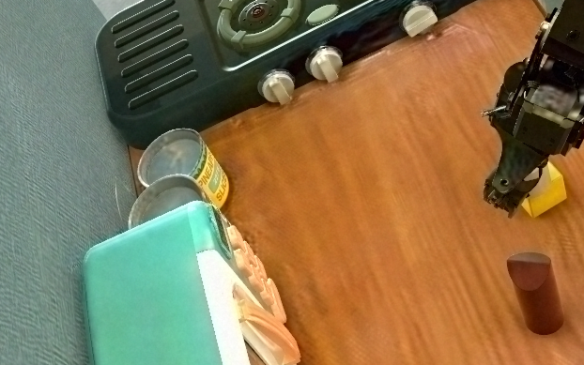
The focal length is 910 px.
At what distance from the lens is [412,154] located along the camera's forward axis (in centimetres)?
76.3

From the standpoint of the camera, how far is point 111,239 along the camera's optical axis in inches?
24.61

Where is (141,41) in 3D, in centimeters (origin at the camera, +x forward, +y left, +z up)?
(90.6, 15.0, 14.0)

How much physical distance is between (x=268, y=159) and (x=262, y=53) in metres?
0.100

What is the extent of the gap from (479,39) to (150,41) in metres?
0.316

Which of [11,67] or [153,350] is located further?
[11,67]

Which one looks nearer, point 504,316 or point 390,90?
point 504,316

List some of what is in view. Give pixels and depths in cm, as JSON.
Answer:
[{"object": "stove knob", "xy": [418, 23], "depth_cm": 81.7}, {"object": "dark brown pointed block", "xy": [536, 276], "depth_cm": 58.0}]

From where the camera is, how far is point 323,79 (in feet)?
2.758

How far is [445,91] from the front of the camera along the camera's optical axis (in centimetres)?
79.0

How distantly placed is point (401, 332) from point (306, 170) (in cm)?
18.4

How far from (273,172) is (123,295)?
25.4 cm

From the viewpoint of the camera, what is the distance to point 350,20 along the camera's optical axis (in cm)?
82.0

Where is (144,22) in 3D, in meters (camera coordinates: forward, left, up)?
(0.922, 0.150, 0.161)

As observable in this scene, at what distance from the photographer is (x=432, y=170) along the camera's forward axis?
74.7 centimetres

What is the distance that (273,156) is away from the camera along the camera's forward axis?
0.815 meters

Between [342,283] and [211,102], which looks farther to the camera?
[211,102]

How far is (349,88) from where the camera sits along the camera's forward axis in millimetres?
831
